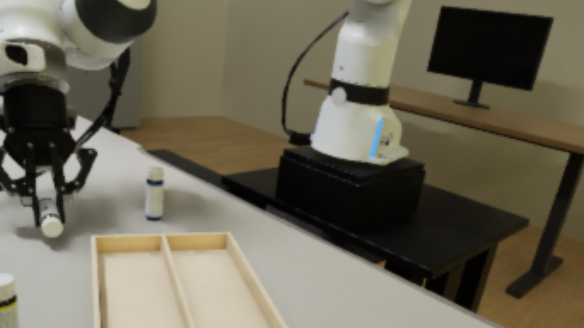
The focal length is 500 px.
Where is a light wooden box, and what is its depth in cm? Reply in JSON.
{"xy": [210, 315], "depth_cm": 54.0}
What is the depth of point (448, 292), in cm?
94.8
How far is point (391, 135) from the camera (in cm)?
102.5
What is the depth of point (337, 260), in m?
0.72
